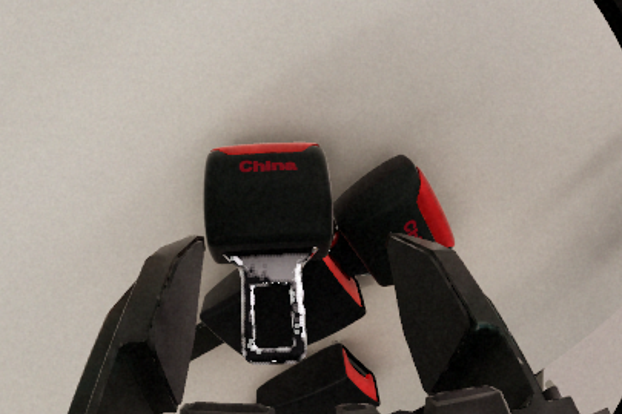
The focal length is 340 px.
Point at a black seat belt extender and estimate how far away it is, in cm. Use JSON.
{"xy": [264, 223], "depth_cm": 11.8}
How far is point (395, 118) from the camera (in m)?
0.142
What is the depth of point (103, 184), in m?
0.155
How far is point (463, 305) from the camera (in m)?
0.063
